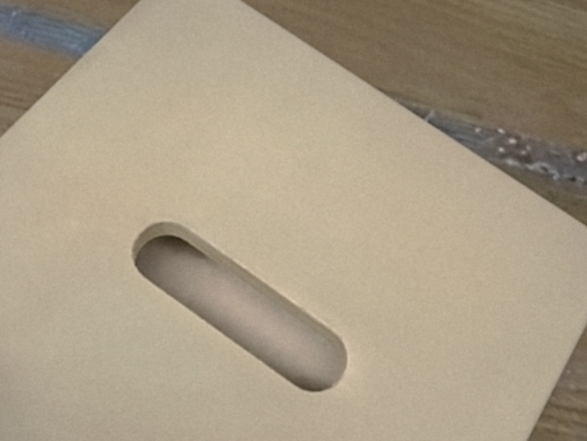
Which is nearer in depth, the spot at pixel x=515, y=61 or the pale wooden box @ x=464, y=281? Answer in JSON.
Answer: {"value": "pale wooden box @ x=464, y=281"}
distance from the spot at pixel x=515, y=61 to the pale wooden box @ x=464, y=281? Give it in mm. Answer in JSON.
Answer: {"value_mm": 214}
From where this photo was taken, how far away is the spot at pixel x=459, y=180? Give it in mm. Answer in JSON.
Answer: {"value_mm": 186}
